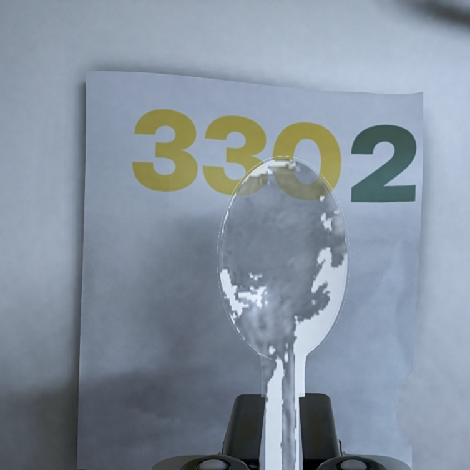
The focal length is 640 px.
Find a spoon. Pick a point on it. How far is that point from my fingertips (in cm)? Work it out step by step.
Where the fingertips would meet: at (283, 440), depth ≈ 14.2 cm
Spoon: at (283, 265), depth ≈ 13.8 cm
Forward = object depth - fingertip depth = 13.8 - 14.2 = -0.4 cm
Right of the fingertips ≈ 0.0 cm
Down from the fingertips ≈ -3.9 cm
Total distance = √(forward² + right² + down²) = √((-0.4)² + 0.0² + (-3.9)²) = 3.9 cm
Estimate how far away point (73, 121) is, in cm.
22.6
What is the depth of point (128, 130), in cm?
21.4
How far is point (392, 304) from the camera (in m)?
0.232
